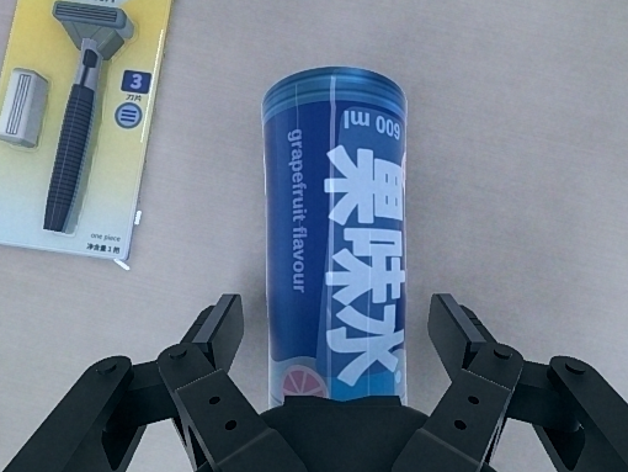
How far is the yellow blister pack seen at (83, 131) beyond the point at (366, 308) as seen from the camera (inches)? Roughly 2.7 inches.
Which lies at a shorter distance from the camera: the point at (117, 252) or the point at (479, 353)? Looks like the point at (479, 353).
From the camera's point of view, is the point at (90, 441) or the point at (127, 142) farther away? The point at (127, 142) is deeper.
